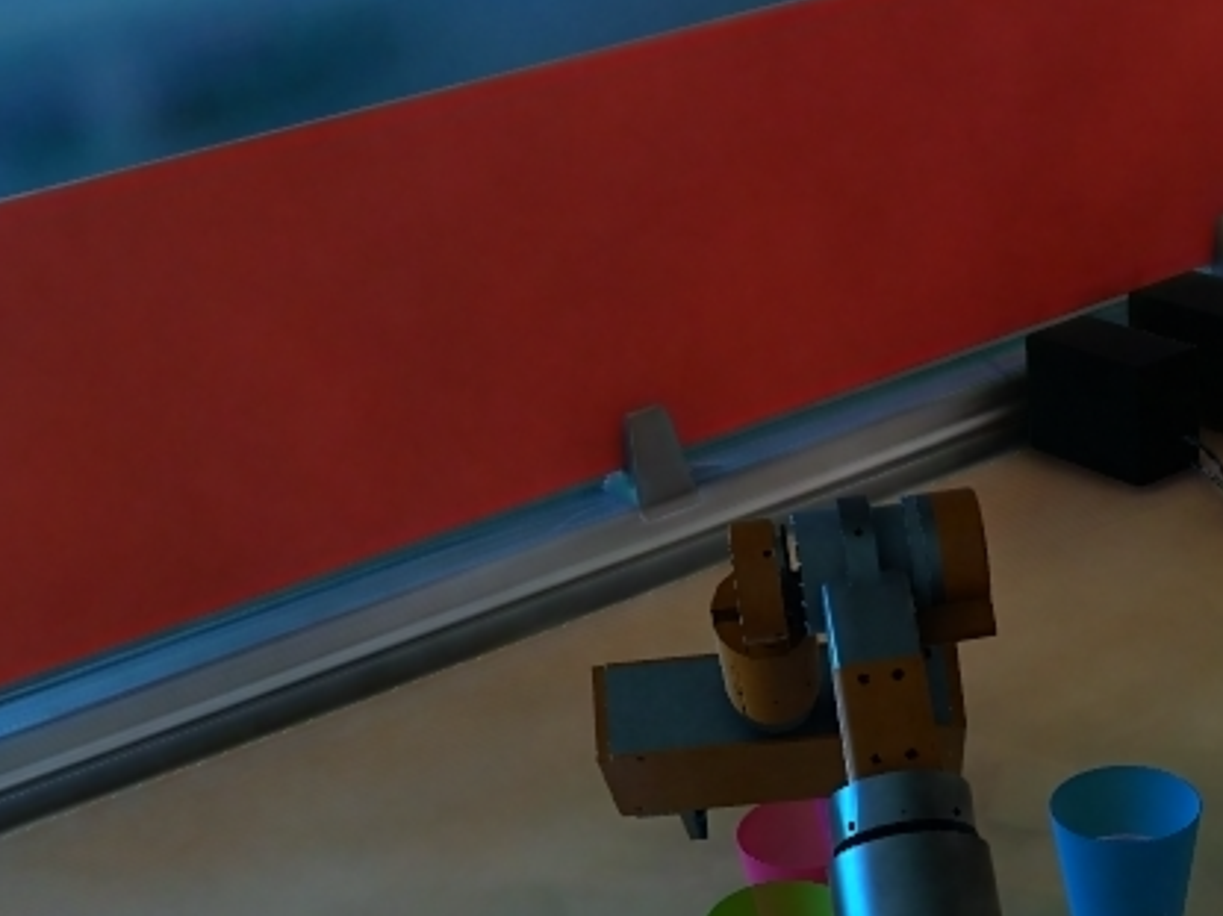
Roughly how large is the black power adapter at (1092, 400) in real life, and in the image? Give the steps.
Actual size ≈ 13.7 cm
Edge pixels: (1029, 400), (1199, 400)
Size in the image = 1199 - 1029 = 170 px
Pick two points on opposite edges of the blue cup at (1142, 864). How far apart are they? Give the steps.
Actual size ≈ 6.4 cm
Edge pixels: (1060, 864), (1189, 864)
Size in the image = 1189 - 1060 = 129 px
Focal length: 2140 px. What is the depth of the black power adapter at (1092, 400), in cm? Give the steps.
Distance from the camera = focal length · actual size / size in the image = 2140 · 13.7 / 170 = 172.5 cm
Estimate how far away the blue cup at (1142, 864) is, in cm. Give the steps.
Distance from the camera = focal length · actual size / size in the image = 2140 · 6.4 / 129 = 106.2 cm
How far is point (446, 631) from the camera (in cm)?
152.0
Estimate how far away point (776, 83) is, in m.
1.56
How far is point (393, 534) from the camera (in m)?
1.52
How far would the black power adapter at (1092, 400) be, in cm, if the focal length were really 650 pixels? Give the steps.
Distance from the camera = focal length · actual size / size in the image = 650 · 13.7 / 170 = 52.4 cm
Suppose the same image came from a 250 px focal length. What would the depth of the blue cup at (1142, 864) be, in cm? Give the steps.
Distance from the camera = focal length · actual size / size in the image = 250 · 6.4 / 129 = 12.4 cm
